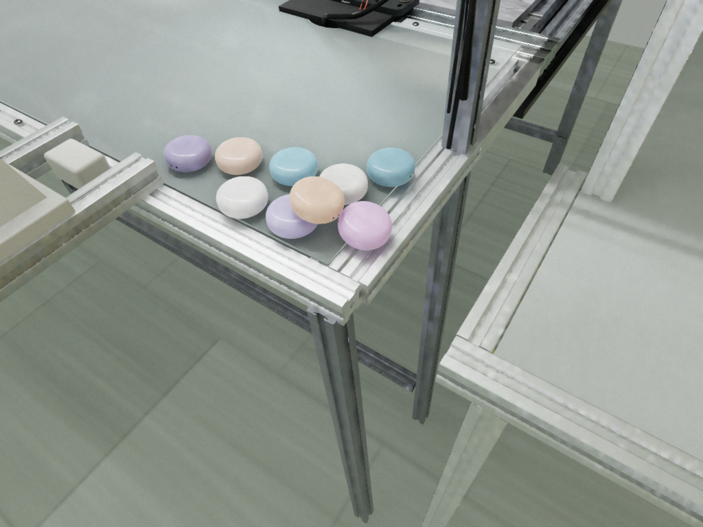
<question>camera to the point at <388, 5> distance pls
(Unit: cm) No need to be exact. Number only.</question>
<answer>72</answer>
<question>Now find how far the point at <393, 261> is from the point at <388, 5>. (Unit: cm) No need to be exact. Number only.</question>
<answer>49</answer>
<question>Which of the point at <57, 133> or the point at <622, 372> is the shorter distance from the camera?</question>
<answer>point at <622, 372></answer>
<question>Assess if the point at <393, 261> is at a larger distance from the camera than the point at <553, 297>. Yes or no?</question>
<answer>yes</answer>
